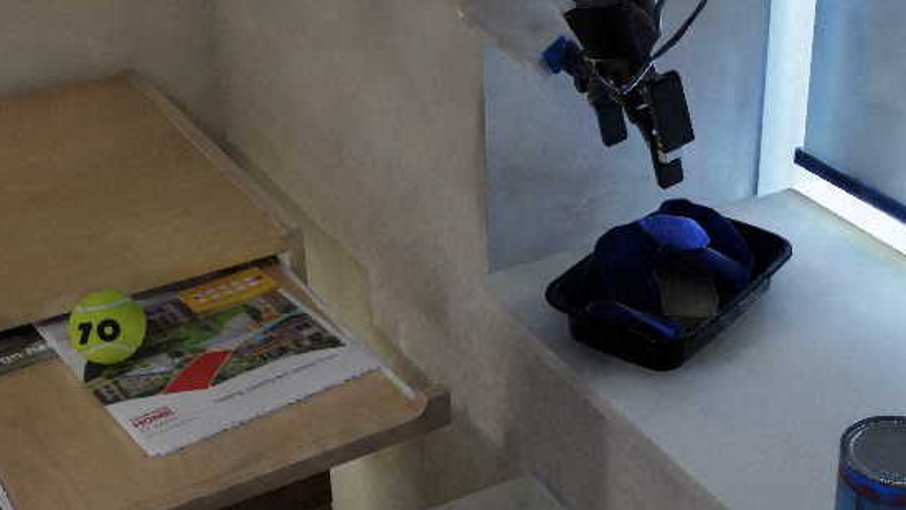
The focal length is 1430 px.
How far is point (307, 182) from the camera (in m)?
1.723
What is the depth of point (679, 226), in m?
1.205
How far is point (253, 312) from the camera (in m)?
1.402
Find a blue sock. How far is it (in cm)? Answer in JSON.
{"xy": [621, 256], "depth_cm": 121.3}
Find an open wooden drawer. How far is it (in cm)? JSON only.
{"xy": [98, 472], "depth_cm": 117.6}
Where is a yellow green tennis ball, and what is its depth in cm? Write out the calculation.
Location: (121, 332)
Edges: (81, 353), (134, 300)
Size in pixels = sqrt((134 - 81)**2 + (353 - 300)**2) = 75 px
Physical size ~ 6.4 cm
Depth = focal length * physical size / size in pixels = 1430 * 6.4 / 75 = 122.0 cm
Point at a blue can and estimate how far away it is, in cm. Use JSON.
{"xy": [901, 484], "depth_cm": 86.5}
